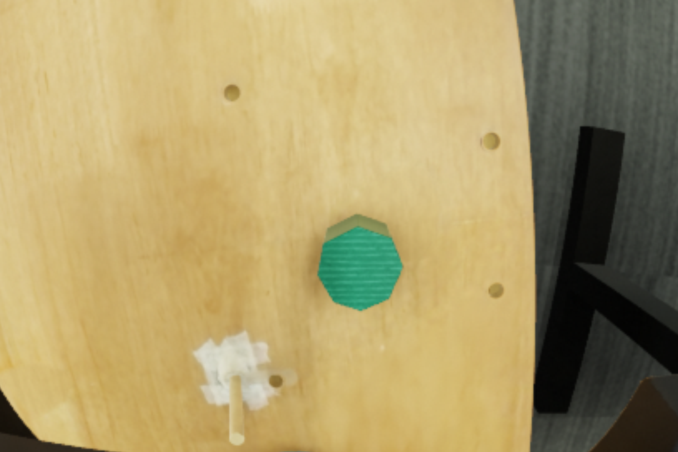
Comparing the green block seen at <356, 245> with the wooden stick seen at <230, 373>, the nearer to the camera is the green block.
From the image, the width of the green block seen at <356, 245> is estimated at 4 centimeters.
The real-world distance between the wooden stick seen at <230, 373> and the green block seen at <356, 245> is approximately 11 centimeters.
